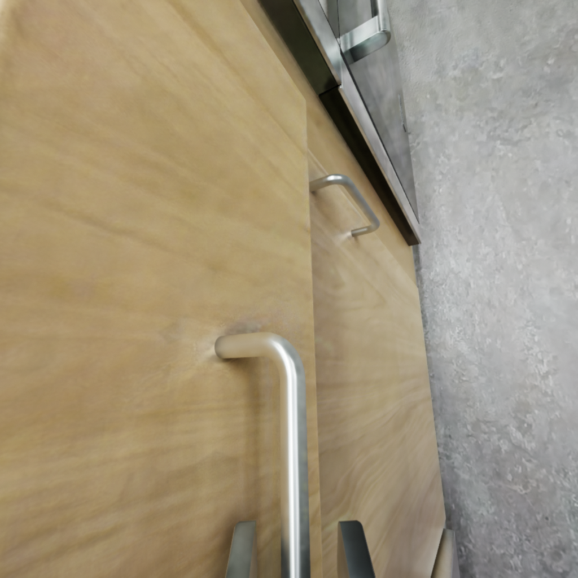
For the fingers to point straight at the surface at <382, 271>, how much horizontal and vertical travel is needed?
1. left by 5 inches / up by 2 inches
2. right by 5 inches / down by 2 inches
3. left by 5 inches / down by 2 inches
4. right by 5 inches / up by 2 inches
4
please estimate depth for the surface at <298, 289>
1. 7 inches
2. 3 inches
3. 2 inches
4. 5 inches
1
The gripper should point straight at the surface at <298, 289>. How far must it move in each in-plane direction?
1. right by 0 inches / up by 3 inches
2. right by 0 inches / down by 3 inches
1
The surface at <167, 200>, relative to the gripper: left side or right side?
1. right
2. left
2
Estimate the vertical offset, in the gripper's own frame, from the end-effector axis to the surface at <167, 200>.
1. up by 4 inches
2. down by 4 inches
1
